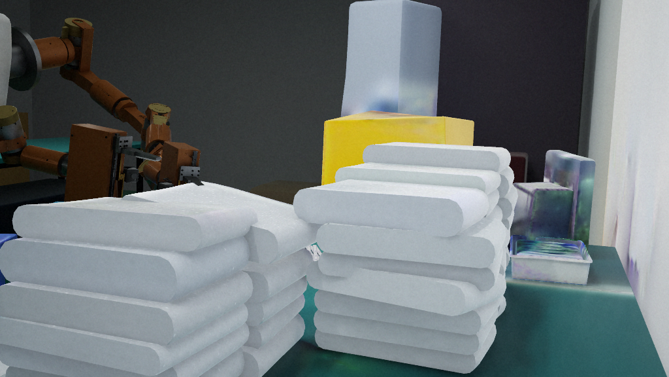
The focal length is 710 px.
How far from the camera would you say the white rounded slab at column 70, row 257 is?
Roughly 92.8 cm.

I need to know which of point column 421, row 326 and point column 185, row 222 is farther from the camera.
The more distant is point column 421, row 326.

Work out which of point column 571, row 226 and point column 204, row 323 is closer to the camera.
Looks like point column 204, row 323.

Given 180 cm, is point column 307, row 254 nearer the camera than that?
Yes

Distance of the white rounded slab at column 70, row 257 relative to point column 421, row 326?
Roughly 54.1 cm.

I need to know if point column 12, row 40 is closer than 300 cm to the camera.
Yes

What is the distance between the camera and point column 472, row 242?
I'd say 106.1 cm.

